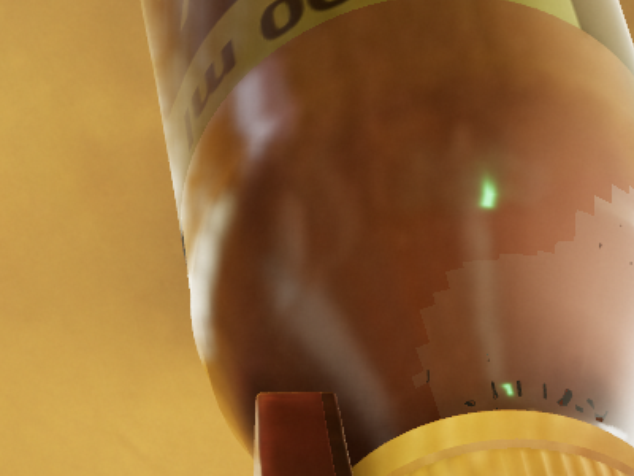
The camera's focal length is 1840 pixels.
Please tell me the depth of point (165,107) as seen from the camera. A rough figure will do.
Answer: Depth: 9 inches.
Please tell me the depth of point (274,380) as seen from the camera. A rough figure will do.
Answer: Depth: 7 inches.
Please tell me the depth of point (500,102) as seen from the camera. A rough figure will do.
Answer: Depth: 7 inches.
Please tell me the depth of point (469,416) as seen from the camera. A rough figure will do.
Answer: Depth: 6 inches.
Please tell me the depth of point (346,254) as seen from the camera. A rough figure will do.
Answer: Depth: 7 inches.
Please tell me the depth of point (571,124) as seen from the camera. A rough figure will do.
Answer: Depth: 7 inches.
